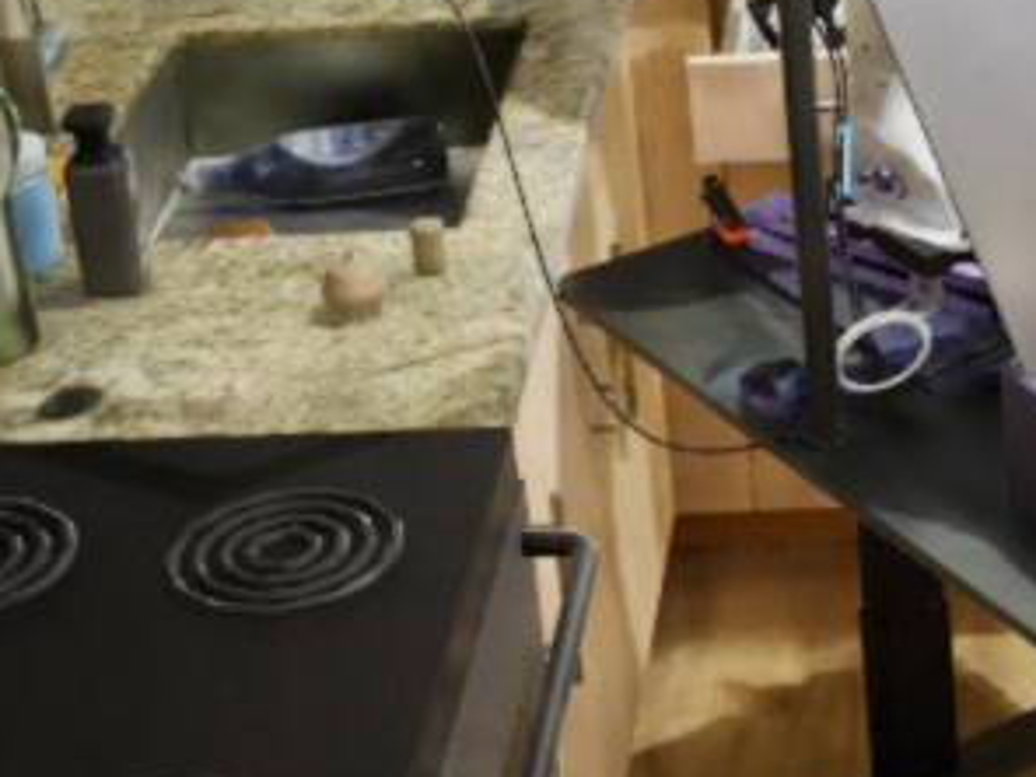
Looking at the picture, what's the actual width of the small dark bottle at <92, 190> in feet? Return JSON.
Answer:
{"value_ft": 0.2}
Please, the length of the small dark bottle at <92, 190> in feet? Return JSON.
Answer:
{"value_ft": 0.5}
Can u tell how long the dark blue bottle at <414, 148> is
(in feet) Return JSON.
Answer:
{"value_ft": 0.9}
